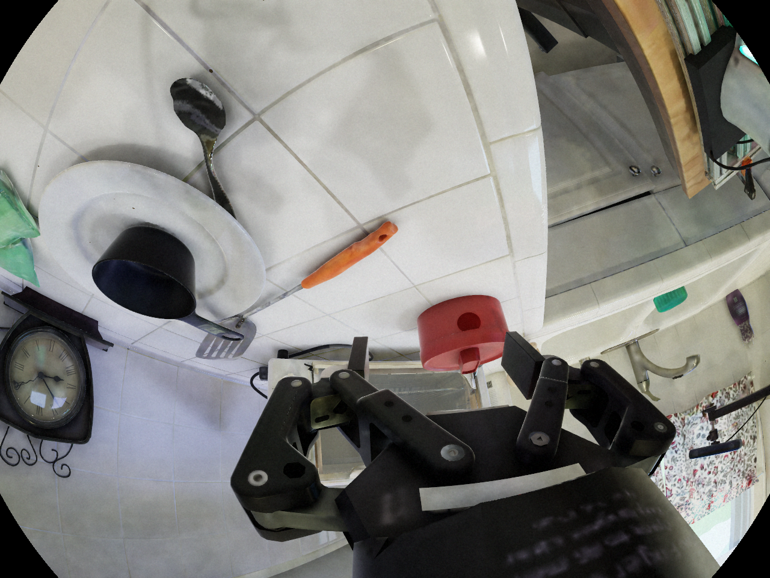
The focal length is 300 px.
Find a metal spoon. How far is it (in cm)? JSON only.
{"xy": [194, 108], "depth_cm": 11.3}
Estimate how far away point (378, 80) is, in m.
0.124
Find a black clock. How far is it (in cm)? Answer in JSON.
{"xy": [70, 390], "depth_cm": 22.4}
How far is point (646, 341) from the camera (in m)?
0.824
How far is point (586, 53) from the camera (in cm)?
72.1
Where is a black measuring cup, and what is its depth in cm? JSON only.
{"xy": [135, 257], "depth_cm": 14.5}
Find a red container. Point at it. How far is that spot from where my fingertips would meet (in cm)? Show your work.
Where the fingertips would meet: pixel (435, 342), depth ≈ 17.0 cm
Red container: pixel (443, 342), depth ≈ 32.5 cm
Ahead = object depth - fingertip depth = 32.5 - 17.0 = 15.5 cm
Right of the fingertips ≈ 3.6 cm
Down from the fingertips ≈ 2.9 cm
Straight-line distance = √(ahead² + right² + down²) = √(15.5² + 3.6² + 2.9²) = 16.2 cm
